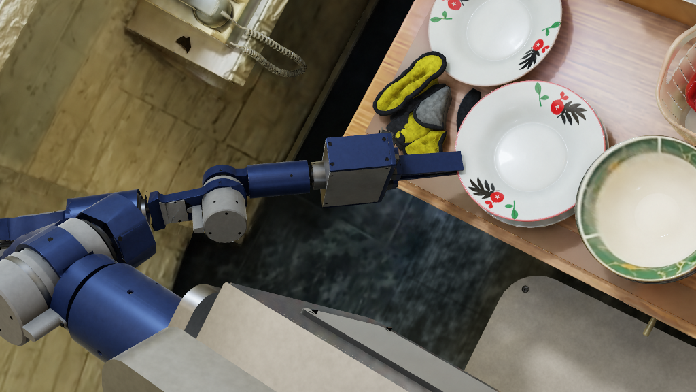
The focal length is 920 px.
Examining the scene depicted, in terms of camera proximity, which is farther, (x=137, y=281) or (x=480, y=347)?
(x=480, y=347)

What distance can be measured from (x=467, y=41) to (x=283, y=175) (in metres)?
0.366

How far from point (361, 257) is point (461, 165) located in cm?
92.8

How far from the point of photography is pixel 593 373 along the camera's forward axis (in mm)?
1483

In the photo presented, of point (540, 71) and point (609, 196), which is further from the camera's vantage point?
point (540, 71)

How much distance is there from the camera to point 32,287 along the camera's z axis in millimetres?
796

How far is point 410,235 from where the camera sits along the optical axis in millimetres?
2074

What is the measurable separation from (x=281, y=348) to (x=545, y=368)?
3.205 feet

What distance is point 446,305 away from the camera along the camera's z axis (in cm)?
200.2

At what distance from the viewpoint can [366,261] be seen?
2.107m

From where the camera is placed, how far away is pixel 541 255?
1.231 m

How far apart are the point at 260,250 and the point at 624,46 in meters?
1.201

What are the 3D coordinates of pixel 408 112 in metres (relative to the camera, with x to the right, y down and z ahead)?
(0.088, -0.120, 1.327)

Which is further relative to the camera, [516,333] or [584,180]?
[516,333]

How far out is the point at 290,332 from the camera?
633 millimetres

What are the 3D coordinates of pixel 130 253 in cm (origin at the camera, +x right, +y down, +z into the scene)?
(-20.6, 5.4, 86.7)

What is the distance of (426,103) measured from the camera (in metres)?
1.309
